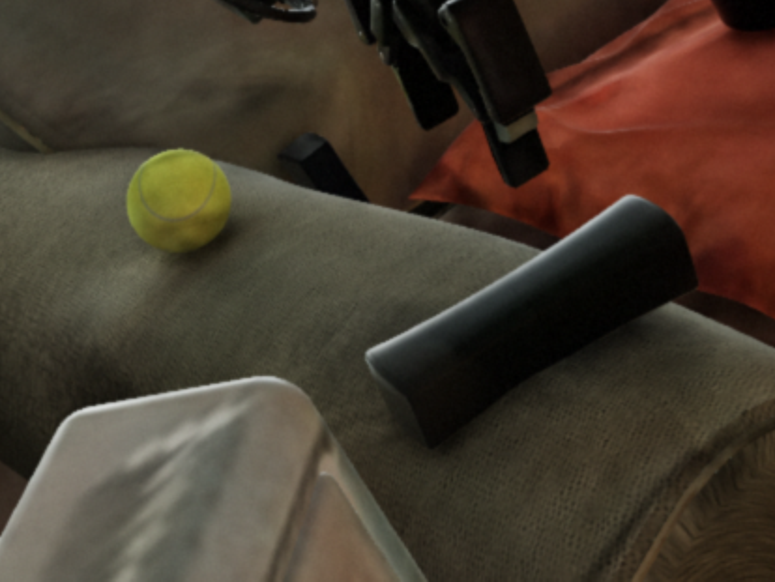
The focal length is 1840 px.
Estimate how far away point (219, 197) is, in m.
1.129
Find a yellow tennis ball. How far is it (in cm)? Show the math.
Position in the image: (167, 210)
Endpoints: (127, 201), (230, 201)
Size in pixels = 230 - 127 = 103 px
Physical size ~ 6.3 cm
Distance from the camera = focal length * physical size / size in pixels = 1840 * 6.3 / 103 = 112.5 cm
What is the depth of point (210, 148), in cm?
138.1
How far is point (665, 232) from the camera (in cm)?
90.4
